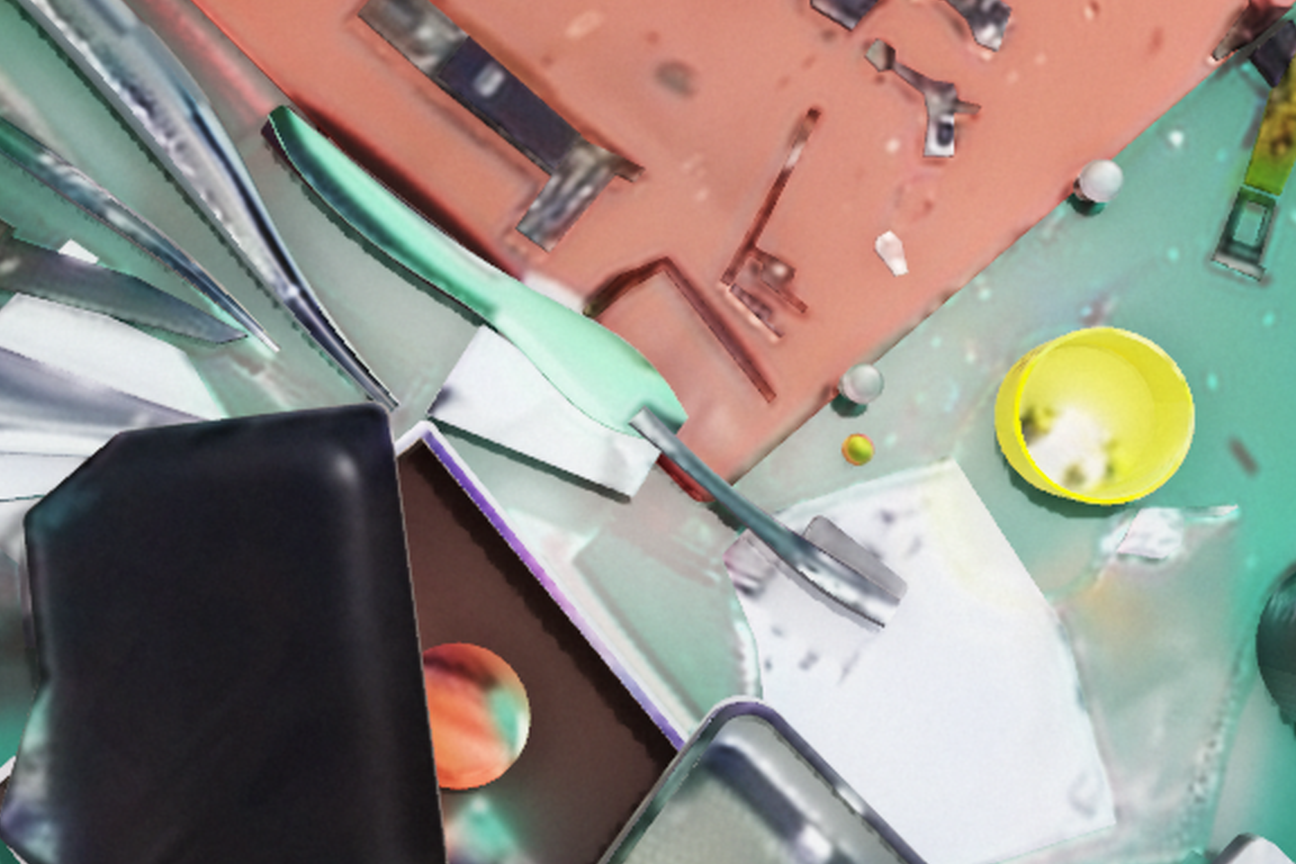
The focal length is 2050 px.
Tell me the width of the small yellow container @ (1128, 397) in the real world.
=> 4.5cm
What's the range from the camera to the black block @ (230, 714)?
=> 45.6cm
